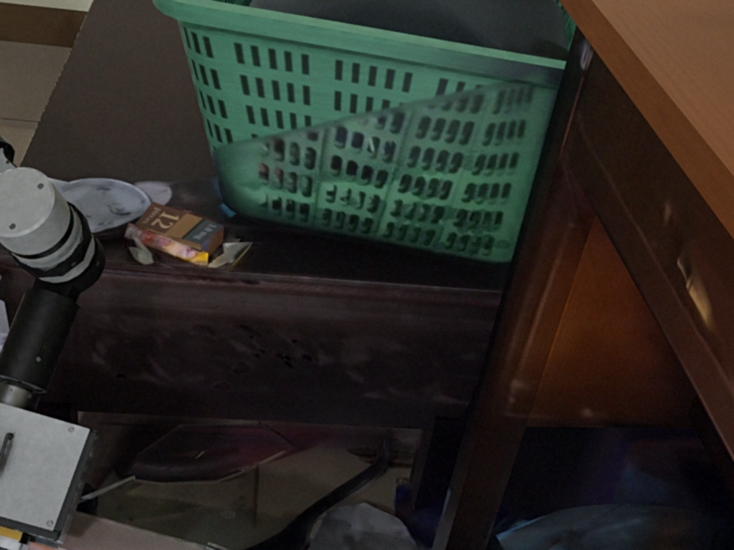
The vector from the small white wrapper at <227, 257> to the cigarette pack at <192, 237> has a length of 4.1cm.
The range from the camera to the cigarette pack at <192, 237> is 97.9cm.
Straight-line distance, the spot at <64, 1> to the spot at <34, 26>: 9.6cm.
